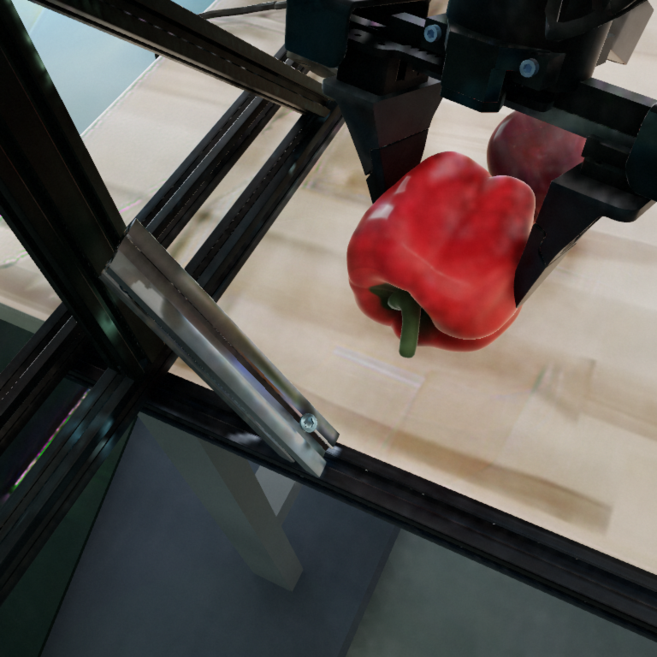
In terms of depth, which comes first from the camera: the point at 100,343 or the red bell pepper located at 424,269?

the red bell pepper located at 424,269

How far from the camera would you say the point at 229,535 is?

96.2 cm

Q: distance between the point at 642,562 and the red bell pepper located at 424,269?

16.3 cm

